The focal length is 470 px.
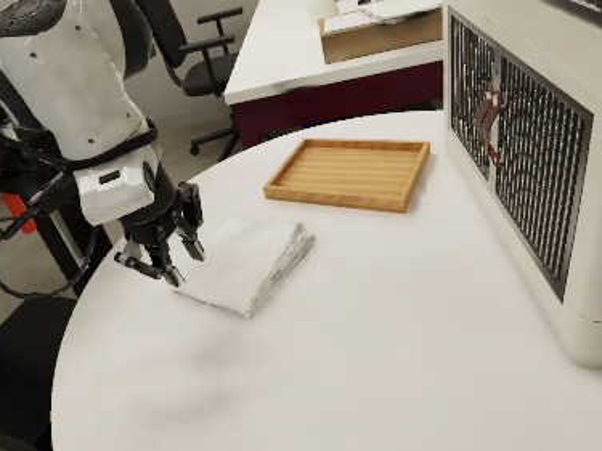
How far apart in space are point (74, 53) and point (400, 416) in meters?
0.446

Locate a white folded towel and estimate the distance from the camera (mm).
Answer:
(257,255), 674 mm

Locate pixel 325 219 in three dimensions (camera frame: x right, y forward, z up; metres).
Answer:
(0.034, 0.751, 0.012)

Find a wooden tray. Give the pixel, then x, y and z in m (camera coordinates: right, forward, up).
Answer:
(329,142), at (0.052, 0.908, 0.163)

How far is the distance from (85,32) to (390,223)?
19.42 inches

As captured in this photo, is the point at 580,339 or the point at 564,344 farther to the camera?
the point at 564,344

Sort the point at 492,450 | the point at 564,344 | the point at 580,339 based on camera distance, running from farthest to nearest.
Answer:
the point at 564,344, the point at 580,339, the point at 492,450

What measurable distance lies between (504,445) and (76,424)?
0.440 meters

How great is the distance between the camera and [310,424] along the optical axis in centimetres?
48.7

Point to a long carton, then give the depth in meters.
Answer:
[358,45], 1.261 meters

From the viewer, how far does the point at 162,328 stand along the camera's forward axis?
2.035 feet

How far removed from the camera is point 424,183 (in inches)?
30.75

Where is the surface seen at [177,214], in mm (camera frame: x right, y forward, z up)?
(-146, 534, 14)

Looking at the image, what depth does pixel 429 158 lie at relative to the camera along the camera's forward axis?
0.839 metres

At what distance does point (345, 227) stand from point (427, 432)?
32.5 cm

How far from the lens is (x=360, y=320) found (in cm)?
58.2

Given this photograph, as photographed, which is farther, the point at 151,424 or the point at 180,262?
the point at 180,262

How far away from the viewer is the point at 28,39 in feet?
1.105

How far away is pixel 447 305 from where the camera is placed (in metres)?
0.580

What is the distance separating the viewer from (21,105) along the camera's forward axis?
40.0cm
